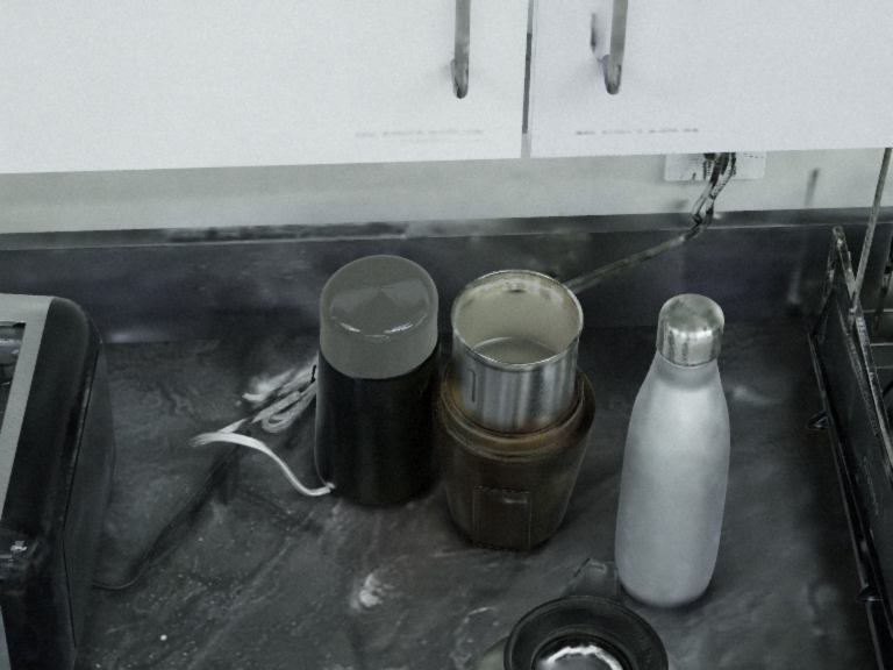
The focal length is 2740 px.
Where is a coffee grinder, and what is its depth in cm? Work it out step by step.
Position in the image: (486, 498)
Edges: (438, 452), (581, 462)
Size in the image = sqrt((581 - 438)^2 + (462 - 452)^2) = 143 px
True size ≈ 9.8 cm
Depth = focal length * true size / size in the image = 2740 * 9.8 / 143 = 187.8 cm
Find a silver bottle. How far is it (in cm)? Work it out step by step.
Position in the image: (686, 512)
Edges: (622, 475), (726, 487)
Size in the image = sqrt((726 - 622)^2 + (487 - 475)^2) = 105 px
True size ≈ 7.0 cm
Depth = focal length * true size / size in the image = 2740 * 7.0 / 105 = 182.7 cm
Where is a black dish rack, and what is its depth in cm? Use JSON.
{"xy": [849, 358], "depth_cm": 190.7}
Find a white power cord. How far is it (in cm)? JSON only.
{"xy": [290, 401], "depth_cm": 200.1}
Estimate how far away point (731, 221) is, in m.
2.03
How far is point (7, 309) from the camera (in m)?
1.83
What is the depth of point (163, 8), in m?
1.46
